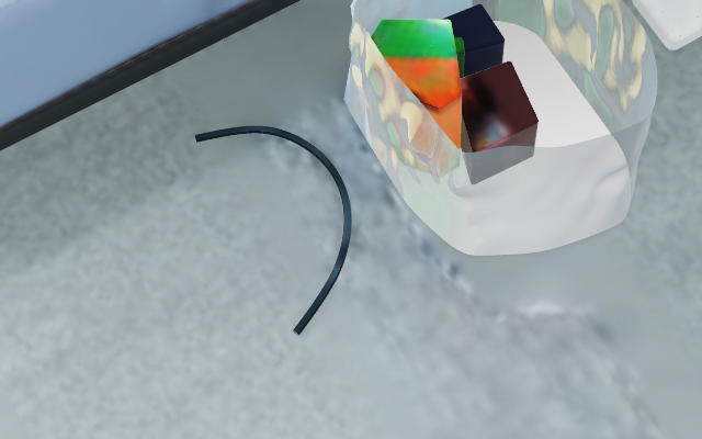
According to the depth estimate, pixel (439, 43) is 4.4 ft from the camera.
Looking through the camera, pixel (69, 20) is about 4.2 ft away.
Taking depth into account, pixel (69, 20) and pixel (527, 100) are 1.3 ft apart.
